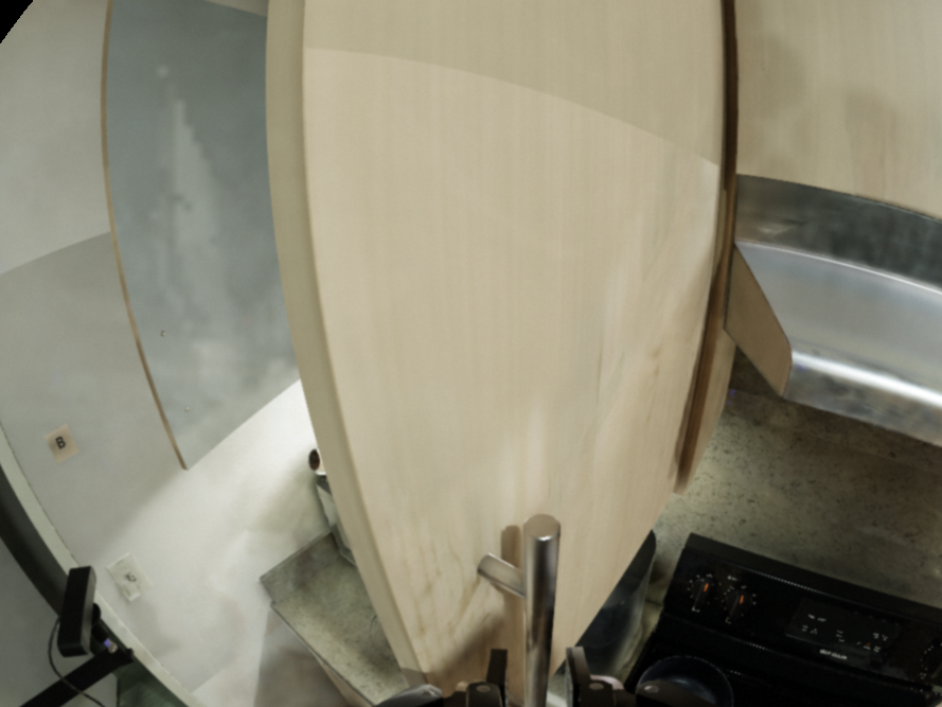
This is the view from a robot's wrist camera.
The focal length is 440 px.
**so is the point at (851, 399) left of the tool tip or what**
No

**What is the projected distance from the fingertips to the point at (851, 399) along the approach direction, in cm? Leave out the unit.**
4.6

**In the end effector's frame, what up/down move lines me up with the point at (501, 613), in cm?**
1.9 up

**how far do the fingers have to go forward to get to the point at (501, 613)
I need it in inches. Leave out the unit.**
0.9

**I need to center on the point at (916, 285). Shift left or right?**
right

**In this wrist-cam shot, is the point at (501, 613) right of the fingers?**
No

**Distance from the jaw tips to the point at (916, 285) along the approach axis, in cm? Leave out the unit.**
7.0

